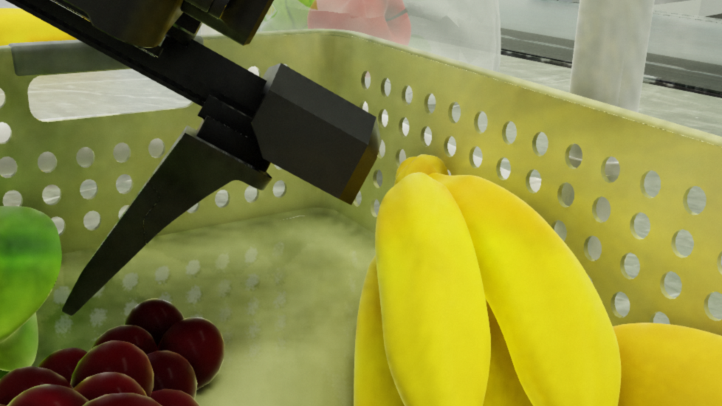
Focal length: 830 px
<question>Depth comparison between point 139,85 and point 466,368: which is farther?</question>
<answer>point 139,85</answer>
<question>Depth comparison between point 498,123 and point 523,224: which is farther?</question>
<answer>point 498,123</answer>
<question>Depth comparison between point 392,201 and point 347,243: which is farther?</question>
<answer>point 347,243</answer>
<question>Point 583,164 is how far from the camera? Answer in centimetres. No need to be exact.</question>
<answer>25</answer>
